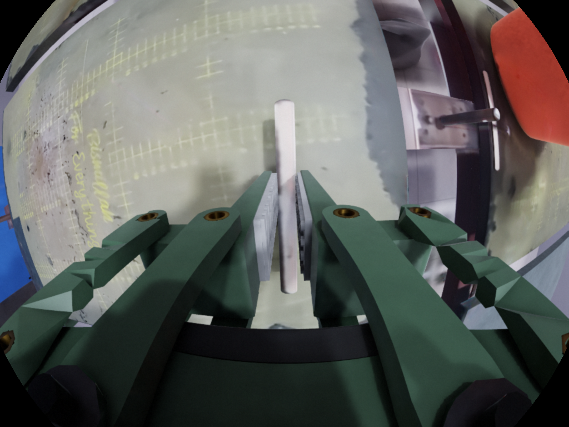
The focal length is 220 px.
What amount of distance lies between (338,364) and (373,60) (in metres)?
0.204

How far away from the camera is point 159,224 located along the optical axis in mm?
46

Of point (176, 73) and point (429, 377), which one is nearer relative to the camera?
point (429, 377)

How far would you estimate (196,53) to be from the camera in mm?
137

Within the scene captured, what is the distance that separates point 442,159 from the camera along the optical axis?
3.495 feet

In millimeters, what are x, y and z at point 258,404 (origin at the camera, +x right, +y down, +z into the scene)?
(-3, 18, 15)

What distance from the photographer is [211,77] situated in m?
0.143

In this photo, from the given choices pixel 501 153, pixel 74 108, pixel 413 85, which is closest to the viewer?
pixel 74 108

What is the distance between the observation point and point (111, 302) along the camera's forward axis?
0.645 ft

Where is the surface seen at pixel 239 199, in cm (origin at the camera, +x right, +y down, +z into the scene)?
(-1.6, -0.5, 7.4)

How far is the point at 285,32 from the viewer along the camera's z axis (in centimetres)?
13.5

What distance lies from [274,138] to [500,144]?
0.891 feet

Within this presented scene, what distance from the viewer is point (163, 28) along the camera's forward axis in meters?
0.126

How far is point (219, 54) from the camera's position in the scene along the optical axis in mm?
138

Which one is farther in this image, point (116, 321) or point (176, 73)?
point (176, 73)

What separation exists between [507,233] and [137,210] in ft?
1.497

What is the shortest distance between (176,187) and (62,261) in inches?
9.48
